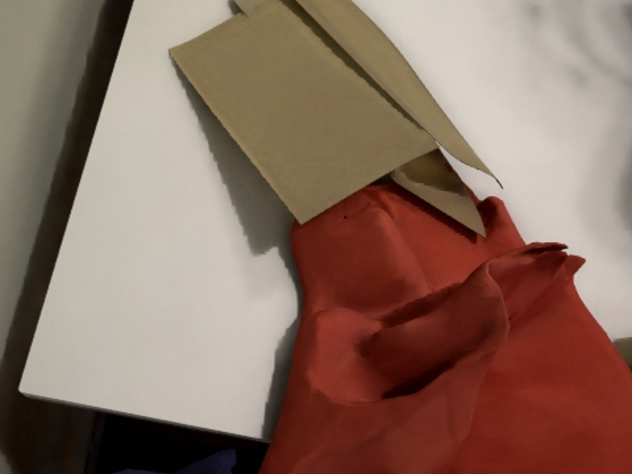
Tell me the distance from the viewpoint to the brown folded paper seen at (325, 103).
1. 12.9 cm 2. 6.9 cm 3. 24.2 cm 4. 45.5 cm
4.

The spot at pixel (270, 353) closer than the spot at pixel (98, 7)?
1. No 2. Yes
2.

camera to the spot at pixel (345, 436) distance pls
1. 88.4 cm 2. 137.3 cm 3. 36.7 cm 4. 56.9 cm
3.

distance camera the spot at pixel (464, 335)
1. 143.6 cm 2. 17.8 cm 3. 71.6 cm 4. 35.7 cm
4.

In terms of depth, which comes first from the camera: the spot at pixel (124, 375) or the spot at pixel (236, 45)?
1. the spot at pixel (236, 45) 2. the spot at pixel (124, 375)
2.

What distance is the spot at pixel (601, 188) from the camera at?
1. 31.3 cm 2. 19.2 cm 3. 51.1 cm
3.

Not the pixel distance, the real one: how far is the spot at pixel (98, 7) from the brown folded paper seen at (325, 103)?
1. 53.1 cm 2. 25.2 cm 3. 11.9 cm
2.

